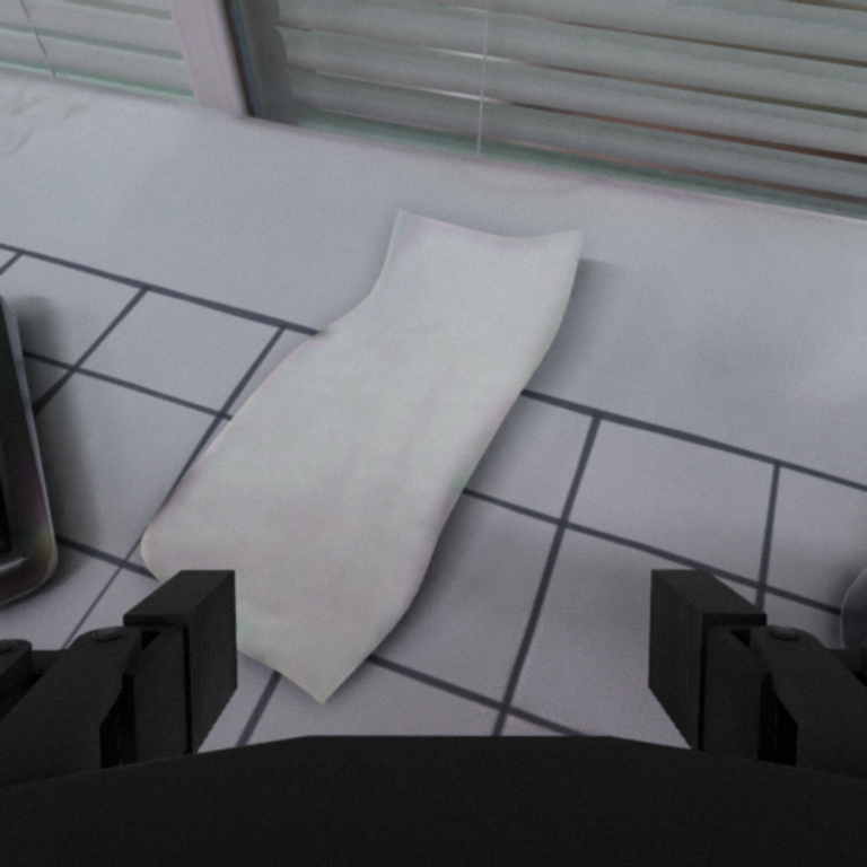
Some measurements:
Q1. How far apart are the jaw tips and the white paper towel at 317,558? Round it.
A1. 0.14 m

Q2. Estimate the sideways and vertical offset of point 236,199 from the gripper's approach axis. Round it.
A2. left by 0.10 m, then up by 0.13 m

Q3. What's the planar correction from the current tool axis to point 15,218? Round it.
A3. left by 0.21 m, then up by 0.11 m

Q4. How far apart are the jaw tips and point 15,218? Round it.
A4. 0.35 m

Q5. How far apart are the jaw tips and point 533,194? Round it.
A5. 0.30 m

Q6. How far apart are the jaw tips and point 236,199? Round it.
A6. 0.31 m

